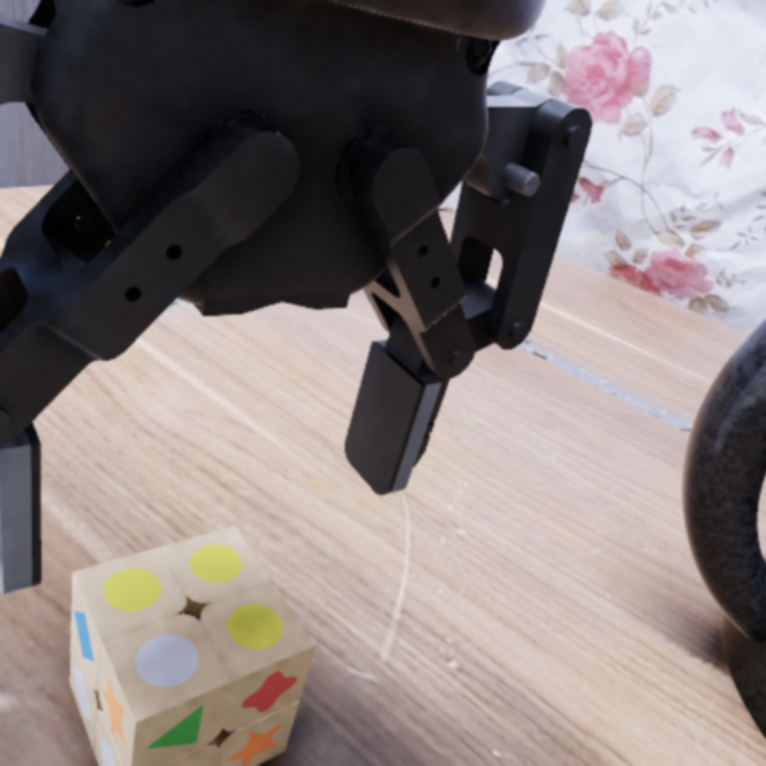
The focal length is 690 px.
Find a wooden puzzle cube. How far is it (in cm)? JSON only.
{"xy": [168, 655], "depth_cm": 17.1}
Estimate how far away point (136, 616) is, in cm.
17.9
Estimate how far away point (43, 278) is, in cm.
10.8
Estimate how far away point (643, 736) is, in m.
0.243
